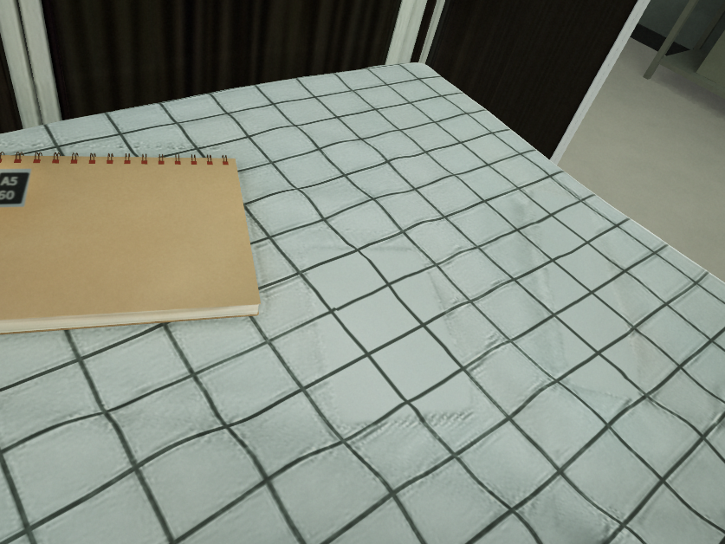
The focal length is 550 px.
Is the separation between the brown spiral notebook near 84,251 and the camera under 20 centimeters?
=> no
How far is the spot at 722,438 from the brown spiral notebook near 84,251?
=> 40.9 centimeters
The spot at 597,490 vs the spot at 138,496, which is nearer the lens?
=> the spot at 138,496
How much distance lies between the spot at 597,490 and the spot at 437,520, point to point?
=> 9.9 centimeters
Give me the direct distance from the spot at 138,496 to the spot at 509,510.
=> 17.9 centimeters
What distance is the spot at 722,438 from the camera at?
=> 35.1 centimeters
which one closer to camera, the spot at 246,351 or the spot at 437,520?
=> the spot at 437,520
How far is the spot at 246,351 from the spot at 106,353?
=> 7.6 centimeters
